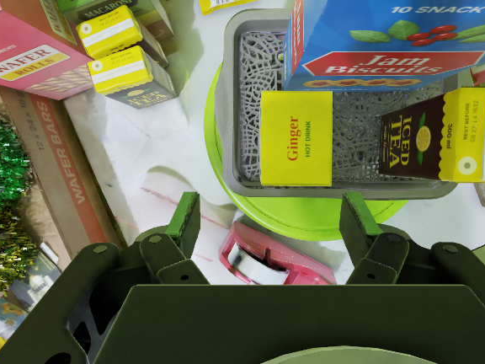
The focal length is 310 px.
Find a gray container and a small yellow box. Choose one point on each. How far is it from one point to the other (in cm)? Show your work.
Gray container: pixel (231, 88), depth ~ 31.2 cm
Small yellow box: pixel (294, 156), depth ~ 21.7 cm
Offset across the image ~ 9.1 cm
Depth offset = 31.2 - 21.7 = 9.5 cm
Total distance = sqrt(offset across the image**2 + depth offset**2) = sqrt(9.1**2 + 9.5**2) = 13.2 cm
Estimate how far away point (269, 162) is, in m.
0.217
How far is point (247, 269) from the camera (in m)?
0.408
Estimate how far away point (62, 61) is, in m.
0.376
